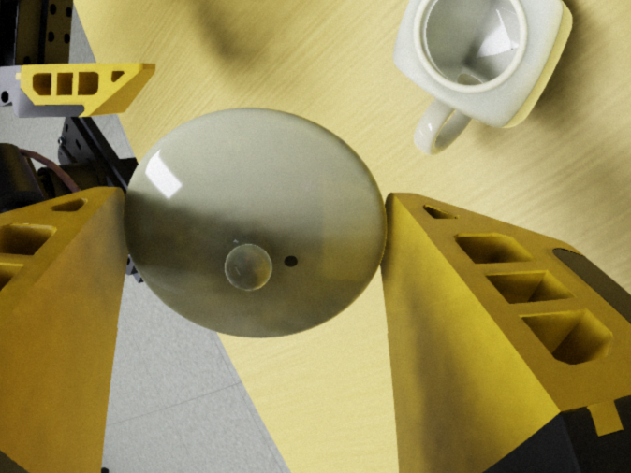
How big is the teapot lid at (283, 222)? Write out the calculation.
Actual size ~ 5.1 cm
Edge pixels: (123, 222), (386, 222)
Size in the image = 386 - 123 = 263 px
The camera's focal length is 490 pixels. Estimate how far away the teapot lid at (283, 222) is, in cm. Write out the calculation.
Distance = focal length * actual size / size in the image = 490 * 5.1 / 263 = 9.5 cm
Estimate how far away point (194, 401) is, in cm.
179.3
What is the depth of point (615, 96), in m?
0.18
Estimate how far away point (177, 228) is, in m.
0.09
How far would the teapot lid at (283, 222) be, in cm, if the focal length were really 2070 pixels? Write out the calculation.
Distance = focal length * actual size / size in the image = 2070 * 5.1 / 263 = 40.1 cm
